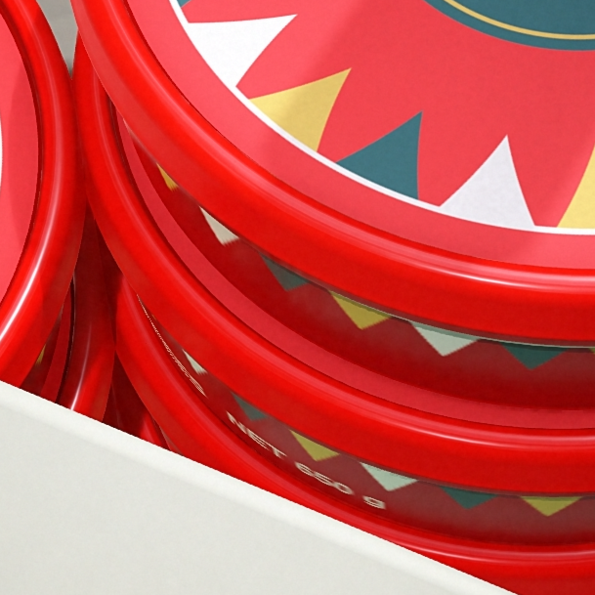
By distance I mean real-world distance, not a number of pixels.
[INFO] range pixel (x=107, y=416) to pixel (x=551, y=471): 189 millimetres
[INFO] more distant: pixel (x=23, y=427) or pixel (x=174, y=416): pixel (x=174, y=416)
[INFO] range to pixel (x=551, y=471): 590 millimetres
[INFO] distance between pixel (x=23, y=427) and pixel (x=296, y=446): 343 millimetres
[INFO] pixel (x=87, y=577) range from camera: 288 millimetres
[INFO] pixel (x=107, y=416) depth (from camera): 740 millimetres
[INFO] camera depth of pixel (x=296, y=446): 630 millimetres
